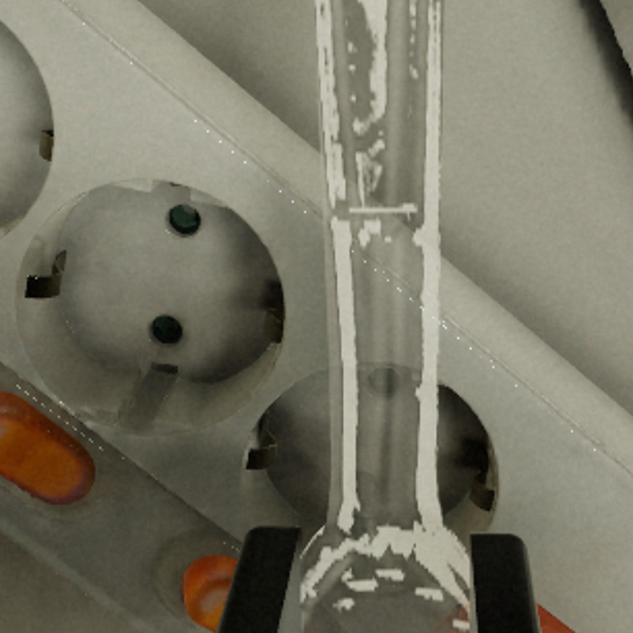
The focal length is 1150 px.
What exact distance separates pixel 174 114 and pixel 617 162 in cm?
8.1

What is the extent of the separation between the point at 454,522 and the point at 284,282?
0.176ft

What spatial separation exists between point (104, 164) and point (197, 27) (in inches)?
1.71

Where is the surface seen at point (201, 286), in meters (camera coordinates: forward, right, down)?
(0.186, -0.018, -0.005)

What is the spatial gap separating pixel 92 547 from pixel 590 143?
106 mm

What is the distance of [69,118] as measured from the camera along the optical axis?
0.162 metres

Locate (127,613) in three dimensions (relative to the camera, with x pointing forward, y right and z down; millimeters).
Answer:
(192, -30, 47)

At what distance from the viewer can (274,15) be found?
7.62 inches

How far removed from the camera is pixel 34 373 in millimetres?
174

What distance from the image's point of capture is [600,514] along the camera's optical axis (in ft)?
0.574

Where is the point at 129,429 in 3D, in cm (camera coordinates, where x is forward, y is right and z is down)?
(17.7, -2.8, 1.7)

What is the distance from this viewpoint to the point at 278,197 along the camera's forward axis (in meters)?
0.163

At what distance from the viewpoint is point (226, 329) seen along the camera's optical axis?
0.188m

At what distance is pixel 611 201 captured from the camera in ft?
0.654

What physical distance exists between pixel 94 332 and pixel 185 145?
4.2 cm

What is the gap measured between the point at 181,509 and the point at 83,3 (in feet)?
0.256

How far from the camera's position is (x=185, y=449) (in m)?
0.176

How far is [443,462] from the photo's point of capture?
19.3 centimetres
